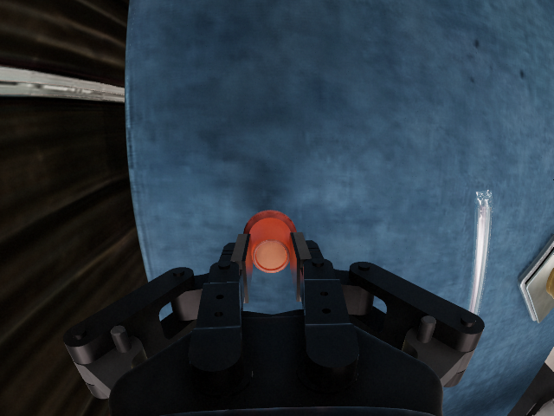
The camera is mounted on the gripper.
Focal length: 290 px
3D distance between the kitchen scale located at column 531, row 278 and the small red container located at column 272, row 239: 30cm
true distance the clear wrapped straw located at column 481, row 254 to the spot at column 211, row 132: 25cm
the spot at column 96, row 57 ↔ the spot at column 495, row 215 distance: 59cm
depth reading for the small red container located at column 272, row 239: 15cm
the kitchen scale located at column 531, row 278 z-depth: 22cm
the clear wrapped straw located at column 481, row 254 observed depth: 21cm
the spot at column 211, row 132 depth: 19cm
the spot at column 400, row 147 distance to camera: 20cm
